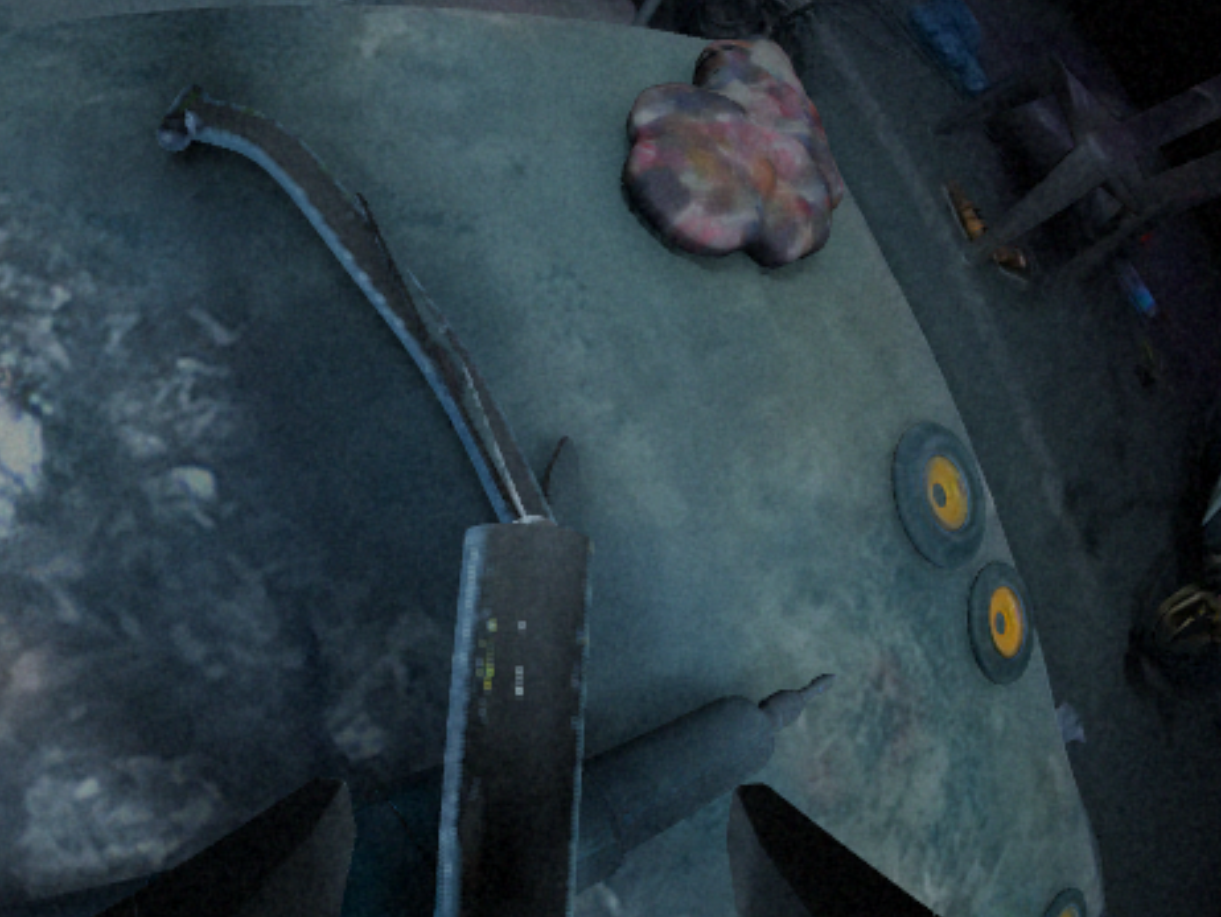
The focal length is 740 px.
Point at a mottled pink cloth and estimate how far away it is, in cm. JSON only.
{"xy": [754, 183], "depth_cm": 38.1}
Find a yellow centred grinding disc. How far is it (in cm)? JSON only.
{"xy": [913, 458], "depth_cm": 41.8}
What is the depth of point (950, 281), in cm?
154.0
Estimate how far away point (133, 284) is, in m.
0.24
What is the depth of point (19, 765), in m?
0.17
